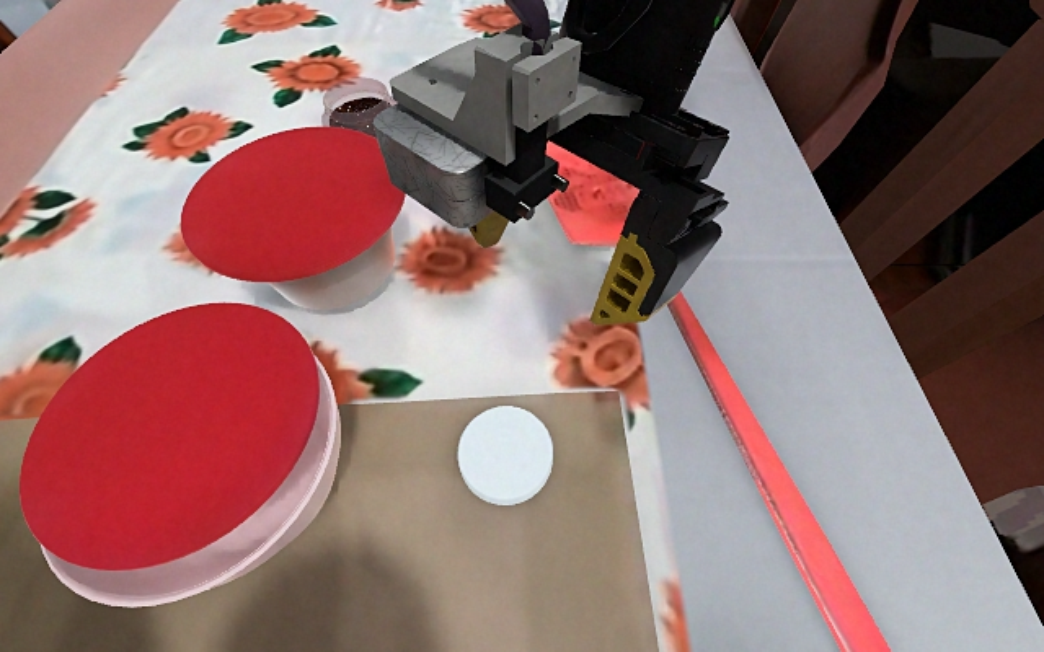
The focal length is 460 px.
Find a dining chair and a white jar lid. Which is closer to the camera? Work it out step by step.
Dining chair: at (933, 188), depth ~ 31.4 cm
White jar lid: at (513, 476), depth ~ 25.9 cm
Compare the depths: 25.9 < 31.4
Closer to the camera: white jar lid
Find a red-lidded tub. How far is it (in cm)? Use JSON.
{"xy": [119, 457], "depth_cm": 19.9}
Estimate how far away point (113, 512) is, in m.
0.19
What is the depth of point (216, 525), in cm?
18.3
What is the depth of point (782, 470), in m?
0.27
